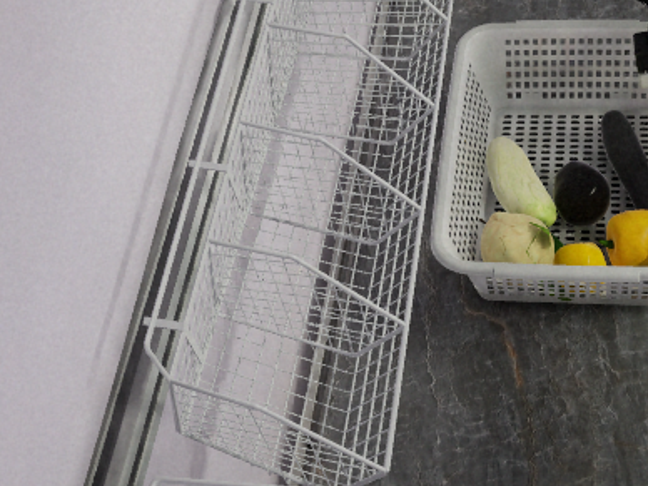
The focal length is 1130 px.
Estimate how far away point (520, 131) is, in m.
1.322
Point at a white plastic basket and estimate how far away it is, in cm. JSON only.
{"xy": [488, 49], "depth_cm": 129.9}
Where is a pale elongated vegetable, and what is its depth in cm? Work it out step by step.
Position in the image: (508, 166)
Edges: (503, 208), (542, 185)
Size in pixels = √((542 - 503)² + (208 - 185)²) = 45 px
Actual size ≈ 4.9 cm
Distance from the camera = focal length × actual size / size in pixels = 1130 × 4.9 / 45 = 123.0 cm
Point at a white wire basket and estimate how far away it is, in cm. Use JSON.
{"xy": [152, 324], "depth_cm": 67.5}
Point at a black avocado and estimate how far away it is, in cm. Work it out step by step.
Position in the image: (577, 177)
Edges: (582, 162), (582, 227)
Size in pixels = 227 - 162 = 65 px
Actual size ≈ 7.1 cm
Distance from the camera = focal length × actual size / size in pixels = 1130 × 7.1 / 65 = 123.4 cm
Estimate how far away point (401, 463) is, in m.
1.091
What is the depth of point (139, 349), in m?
0.743
